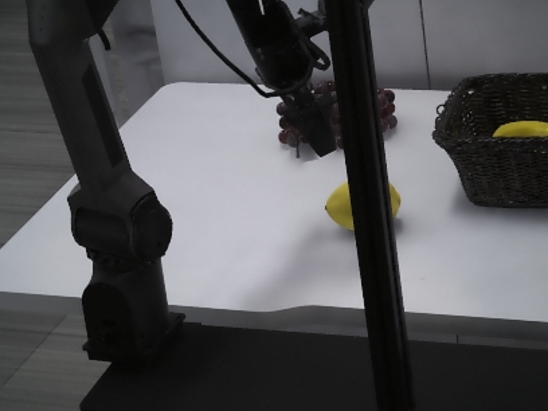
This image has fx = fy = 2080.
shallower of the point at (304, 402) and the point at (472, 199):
the point at (304, 402)
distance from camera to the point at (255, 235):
2.5 m
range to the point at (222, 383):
2.1 m
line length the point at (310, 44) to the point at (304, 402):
0.4 m
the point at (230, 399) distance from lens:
2.1 m
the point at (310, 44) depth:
2.3 m
